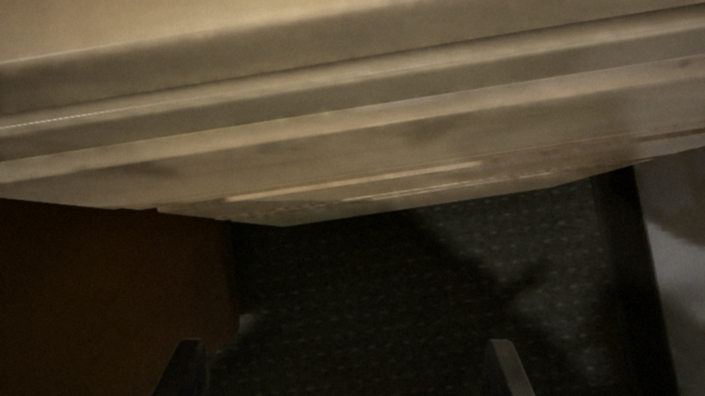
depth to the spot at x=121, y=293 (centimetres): 37.9
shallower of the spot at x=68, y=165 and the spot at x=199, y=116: spot at x=199, y=116
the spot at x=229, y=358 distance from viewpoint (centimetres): 75.5
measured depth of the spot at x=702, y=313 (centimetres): 54.1
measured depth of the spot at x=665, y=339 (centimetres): 61.4
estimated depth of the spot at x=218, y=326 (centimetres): 58.8
